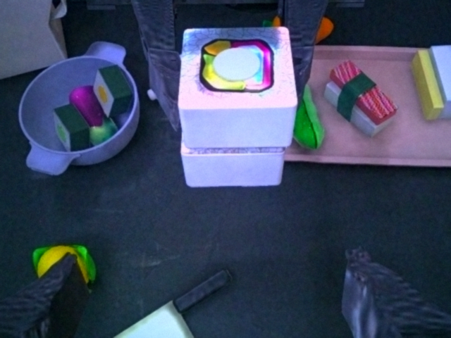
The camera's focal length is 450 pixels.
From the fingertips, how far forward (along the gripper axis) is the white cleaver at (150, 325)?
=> 13.9 cm in the pointing direction.
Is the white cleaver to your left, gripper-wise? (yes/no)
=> Yes.
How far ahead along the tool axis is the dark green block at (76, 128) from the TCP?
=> About 29.1 cm along the axis.
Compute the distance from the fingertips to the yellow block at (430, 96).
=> 41.7 cm in a straight line.
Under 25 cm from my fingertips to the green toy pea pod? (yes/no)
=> No.
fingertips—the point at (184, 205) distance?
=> It's 34.0 cm.
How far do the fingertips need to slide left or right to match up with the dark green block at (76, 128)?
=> Close to 14.3 cm to the left.
